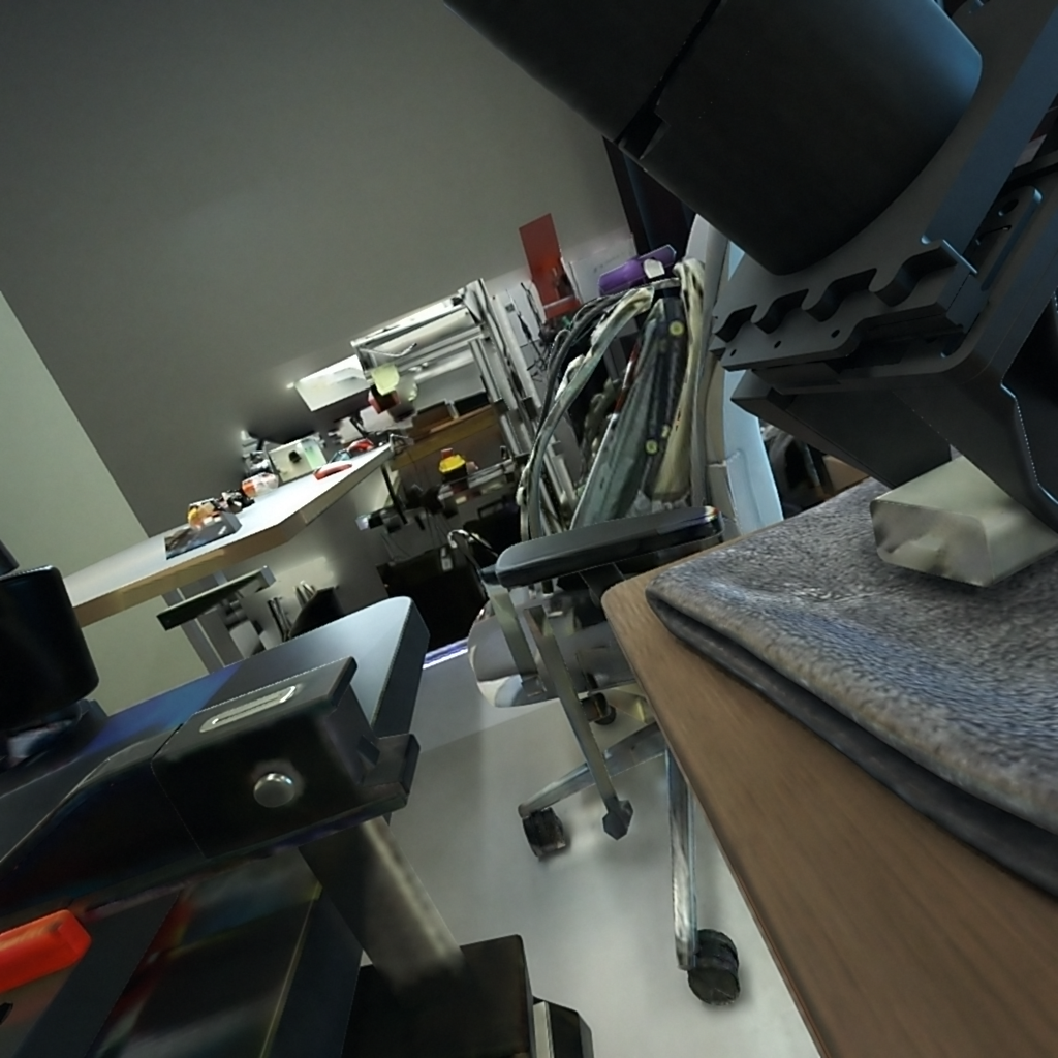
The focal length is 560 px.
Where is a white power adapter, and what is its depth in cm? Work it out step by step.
Location: (974, 536)
Edge pixels: (890, 564), (1014, 500)
Span in pixels = √((1014 - 890)² + (564 - 500)²) = 140 px
Physical span ≈ 4.0 cm
Distance = focal length · physical span / span in pixels = 560 · 4.0 / 140 = 16.0 cm
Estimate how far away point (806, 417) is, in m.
0.175
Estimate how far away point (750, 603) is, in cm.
18.8
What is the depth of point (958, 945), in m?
0.105
